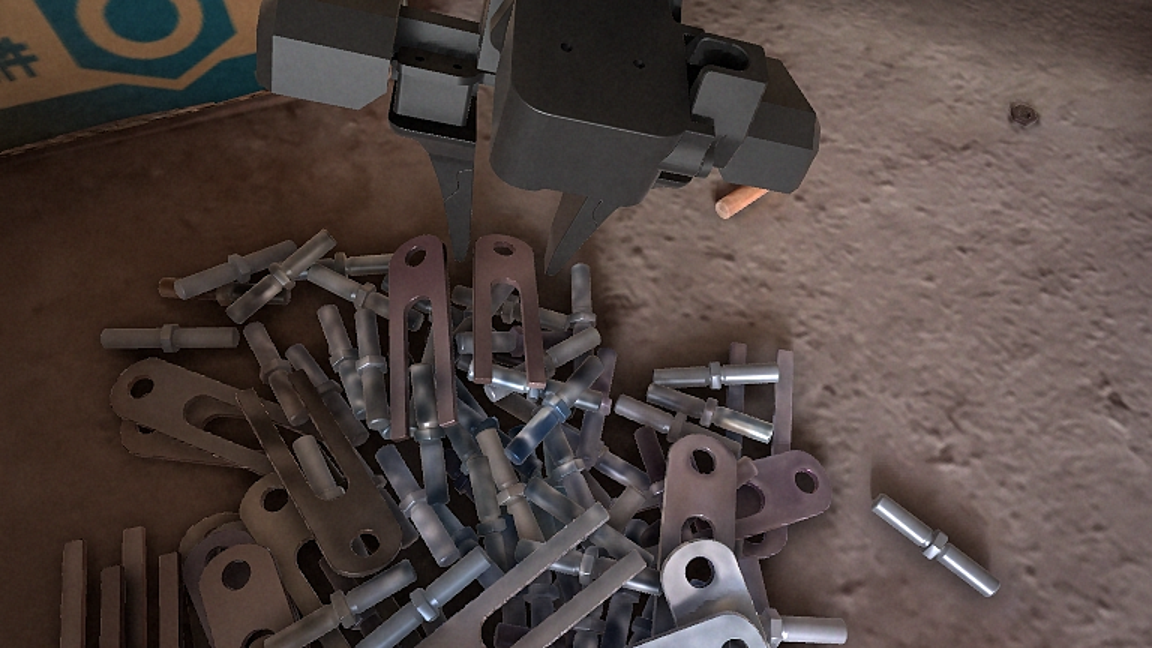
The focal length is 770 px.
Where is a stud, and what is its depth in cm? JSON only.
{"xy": [176, 338], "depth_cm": 30.7}
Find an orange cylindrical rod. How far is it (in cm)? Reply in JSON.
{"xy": [740, 194], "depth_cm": 36.0}
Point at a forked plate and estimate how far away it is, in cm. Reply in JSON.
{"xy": [524, 276], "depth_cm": 32.2}
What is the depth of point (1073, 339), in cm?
34.6
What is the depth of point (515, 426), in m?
0.31
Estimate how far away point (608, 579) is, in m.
0.25
